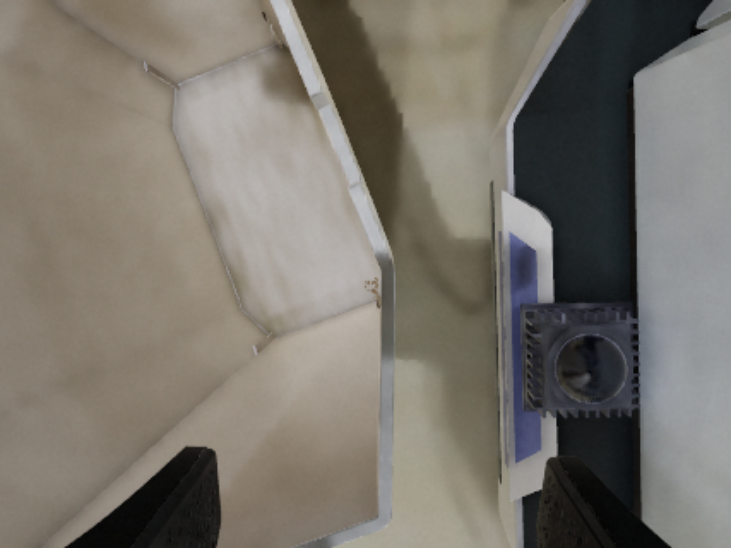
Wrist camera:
Input: What's the depth of point (329, 528) in this frame (cm)? Don't use digits.
Output: Sixteen centimetres.
Input: What's the depth of point (584, 86) in this frame (cm)? Don't use digits.
Output: Forty-three centimetres.
Input: What's the depth of point (23, 285) in this frame (cm)? Don't use digits.
Output: Thirty-two centimetres.
Input: What's the depth of point (408, 218) in this frame (cm)? Don't use digits.
Output: Sixty-two centimetres.
Input: What's the depth of point (214, 269) in this frame (cm)? Don't use digits.
Output: Fifty-nine centimetres.
Input: What's the depth of point (416, 381) in this frame (cm)? Don't use digits.
Output: Sixty-two centimetres.
Input: Depth to point (40, 19), please. Use cm. Don't use digits.
Output: Forty-one centimetres.
